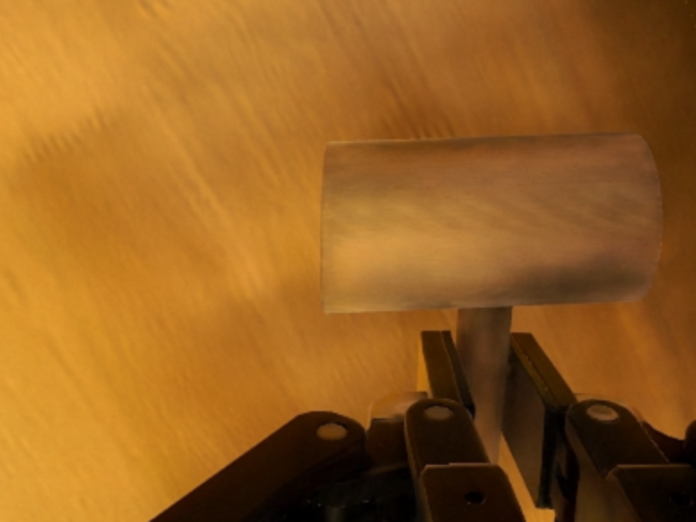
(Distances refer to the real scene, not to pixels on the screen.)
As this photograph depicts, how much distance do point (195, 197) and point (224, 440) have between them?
8.5 centimetres

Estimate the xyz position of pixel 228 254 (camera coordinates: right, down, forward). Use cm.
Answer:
(-3.8, -0.2, 23.4)

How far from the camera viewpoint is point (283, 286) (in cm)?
23.7

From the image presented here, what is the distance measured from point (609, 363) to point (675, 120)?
3.19 inches

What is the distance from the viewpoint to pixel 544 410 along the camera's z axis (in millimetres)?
131

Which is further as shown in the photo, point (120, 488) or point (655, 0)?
point (120, 488)

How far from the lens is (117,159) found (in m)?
0.225

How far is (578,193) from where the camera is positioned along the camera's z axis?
134mm

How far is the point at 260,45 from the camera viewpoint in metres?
0.216

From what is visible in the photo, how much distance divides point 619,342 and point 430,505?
169 mm

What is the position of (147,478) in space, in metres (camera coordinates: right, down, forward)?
(-0.070, 0.076, 0.256)

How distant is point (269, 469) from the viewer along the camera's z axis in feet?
0.349

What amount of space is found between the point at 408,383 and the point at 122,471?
0.341 ft

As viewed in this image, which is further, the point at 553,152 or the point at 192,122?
the point at 192,122

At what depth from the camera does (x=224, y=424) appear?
250 millimetres

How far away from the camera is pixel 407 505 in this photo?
0.123m

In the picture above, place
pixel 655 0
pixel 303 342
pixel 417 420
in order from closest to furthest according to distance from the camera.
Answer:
1. pixel 417 420
2. pixel 655 0
3. pixel 303 342
